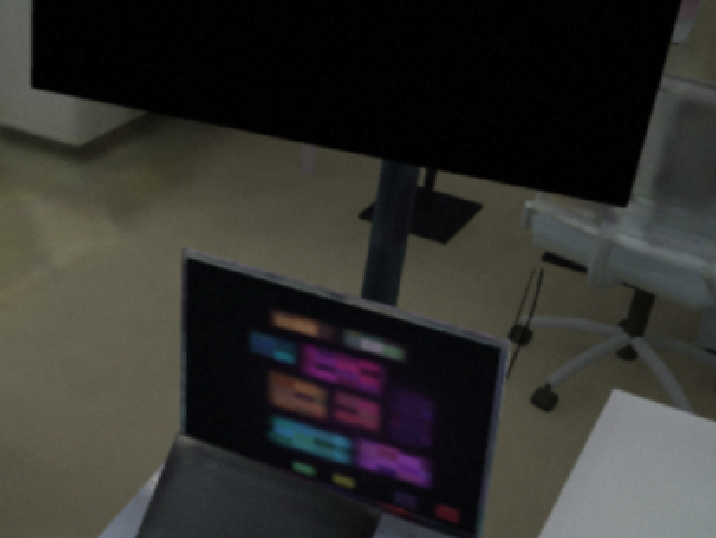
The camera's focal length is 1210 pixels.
Is distance camera to point [567, 533] smaller than 2m?
Options: No | Yes
Answer:
Yes
Compare the depth of point [451, 512] and point [550, 535]; which is closer to the camera?
Options: point [550, 535] | point [451, 512]
Answer:
point [451, 512]
At what distance from the camera does point [484, 370] appear?
Options: 1.1m | 4.7m | 0.6m | 2.3m
Answer:
1.1m
Please report the distance between the lens and point [148, 497].
Options: 2.1m | 1.2m | 0.7m | 0.4m
Answer:
1.2m
Need depth of point [201, 323] from the camera.
Options: 0.7m | 1.2m
Answer:
1.2m
